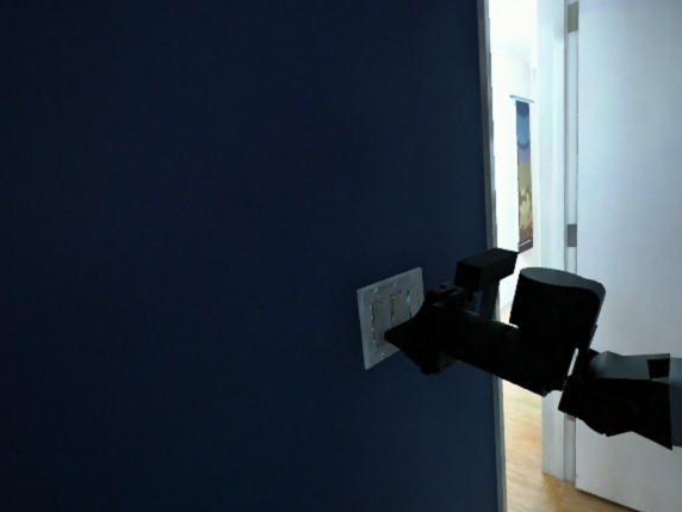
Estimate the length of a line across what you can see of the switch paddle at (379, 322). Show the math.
Real size ~ 6.2 cm
Edges: (378, 303), (382, 347)
Size in pixels = sqrt((382 - 378)**2 + (347 - 303)**2) = 44 px
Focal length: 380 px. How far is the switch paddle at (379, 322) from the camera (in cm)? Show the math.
Depth = focal length * real size / size in pixels = 380 * 6.2 / 44 = 53.5 cm
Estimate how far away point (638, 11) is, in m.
1.157
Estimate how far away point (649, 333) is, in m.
1.324
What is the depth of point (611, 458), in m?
1.502
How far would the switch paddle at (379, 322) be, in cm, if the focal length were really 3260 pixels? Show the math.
Depth = focal length * real size / size in pixels = 3260 * 6.2 / 44 = 459.4 cm
